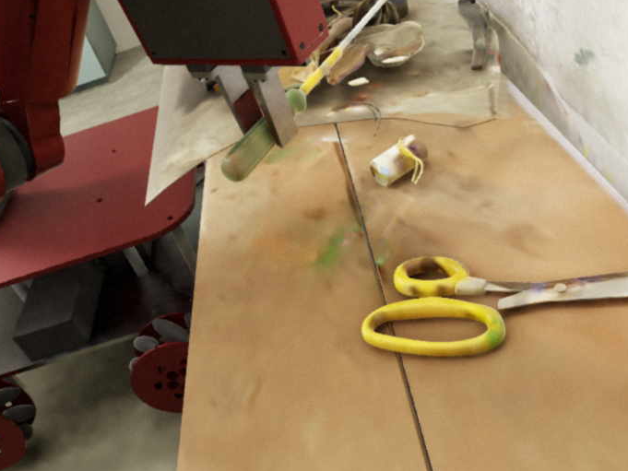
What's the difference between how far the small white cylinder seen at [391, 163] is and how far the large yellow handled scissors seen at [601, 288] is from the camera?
16 cm
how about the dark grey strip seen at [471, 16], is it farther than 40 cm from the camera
yes
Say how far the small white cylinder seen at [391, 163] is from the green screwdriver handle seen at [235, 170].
15 cm
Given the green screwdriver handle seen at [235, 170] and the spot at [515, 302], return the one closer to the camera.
the spot at [515, 302]
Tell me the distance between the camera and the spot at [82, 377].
127 cm
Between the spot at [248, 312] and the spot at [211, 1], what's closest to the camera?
the spot at [211, 1]
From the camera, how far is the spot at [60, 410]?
121 cm
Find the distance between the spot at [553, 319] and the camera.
41 cm
